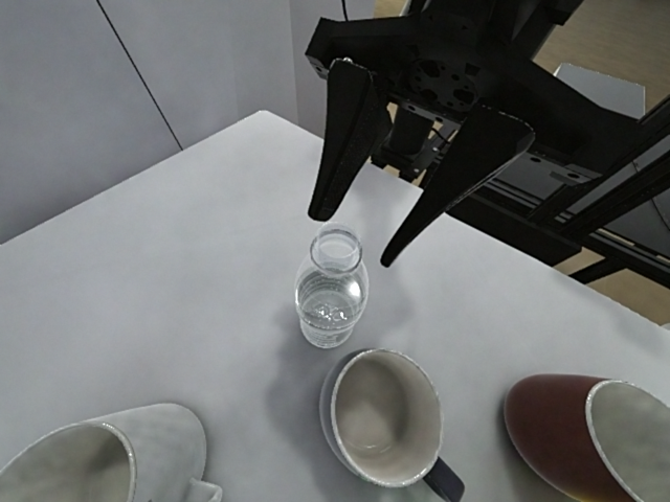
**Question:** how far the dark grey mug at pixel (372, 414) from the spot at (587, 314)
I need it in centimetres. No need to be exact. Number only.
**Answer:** 31

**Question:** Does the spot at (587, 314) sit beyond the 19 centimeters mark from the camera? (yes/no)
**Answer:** yes

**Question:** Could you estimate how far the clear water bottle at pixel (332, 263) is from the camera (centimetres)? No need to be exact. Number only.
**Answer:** 12

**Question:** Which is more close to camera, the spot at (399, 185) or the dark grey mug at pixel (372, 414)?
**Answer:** dark grey mug at pixel (372, 414)

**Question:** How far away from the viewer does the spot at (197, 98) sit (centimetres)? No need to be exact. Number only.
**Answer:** 42

